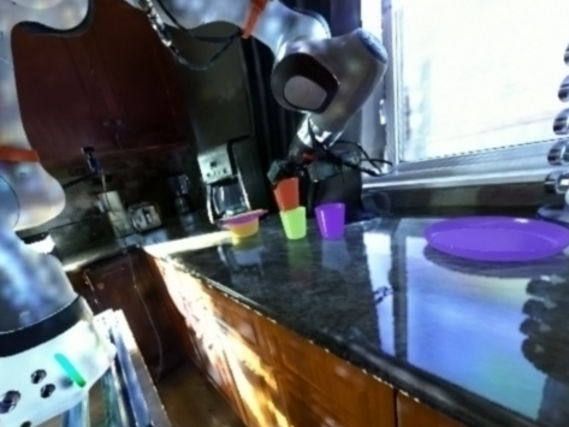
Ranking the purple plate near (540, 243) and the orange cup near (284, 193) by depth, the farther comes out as the orange cup.
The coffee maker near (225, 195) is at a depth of 90.9 cm.
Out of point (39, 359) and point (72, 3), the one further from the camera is point (72, 3).
